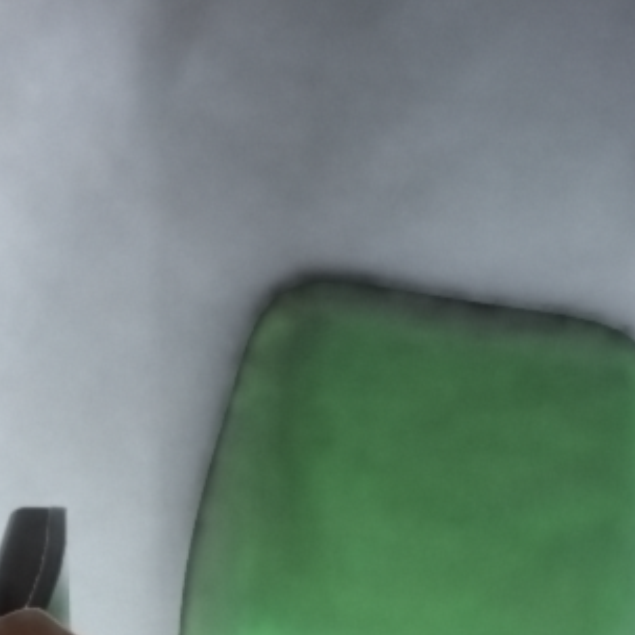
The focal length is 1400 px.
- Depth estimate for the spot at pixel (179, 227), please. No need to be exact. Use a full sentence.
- Measured from the camera, the spot at pixel (179, 227) is 11 inches away.
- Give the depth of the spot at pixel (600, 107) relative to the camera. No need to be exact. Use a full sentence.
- The camera sees the spot at pixel (600, 107) at a depth of 11 inches.
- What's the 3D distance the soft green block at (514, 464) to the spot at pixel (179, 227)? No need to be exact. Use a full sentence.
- In the real scene, the soft green block at (514, 464) and the spot at pixel (179, 227) are separated by 3 inches, point to point.
